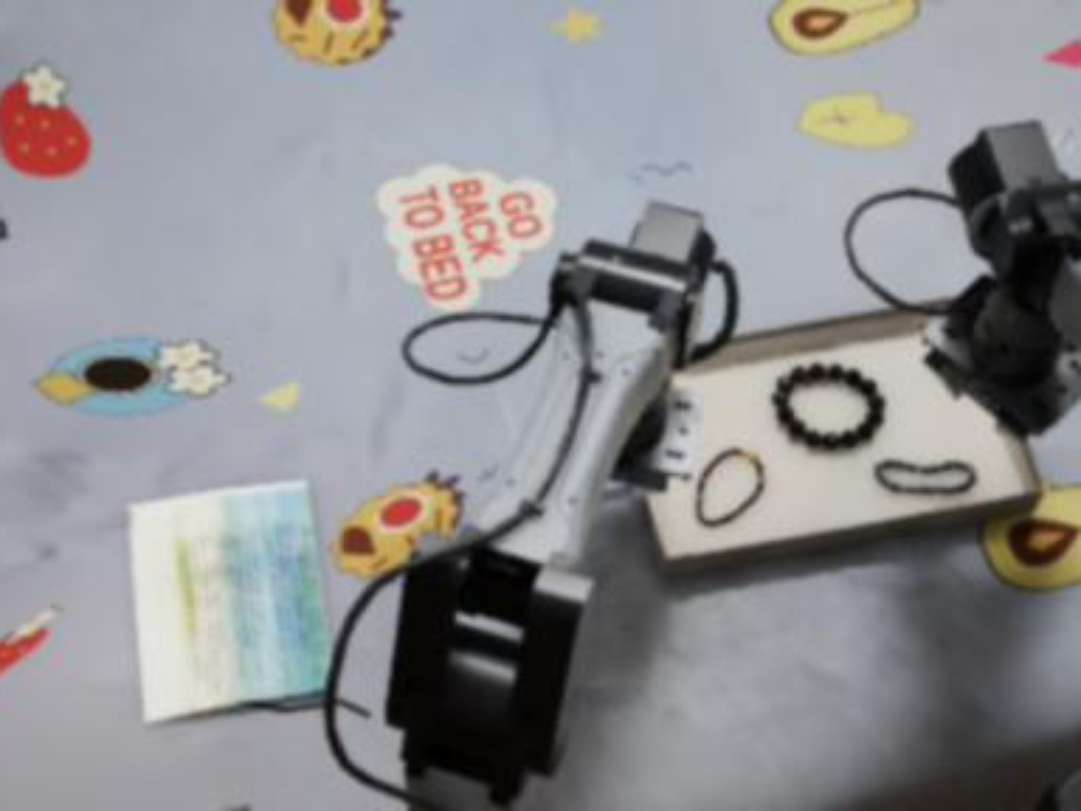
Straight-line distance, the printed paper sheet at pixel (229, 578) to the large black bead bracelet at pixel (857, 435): 50 centimetres.
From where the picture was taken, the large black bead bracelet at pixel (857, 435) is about 123 centimetres away.
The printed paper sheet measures 14 centimetres across.
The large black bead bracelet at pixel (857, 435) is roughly 9 centimetres across.
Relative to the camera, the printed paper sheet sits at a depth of 116 centimetres.
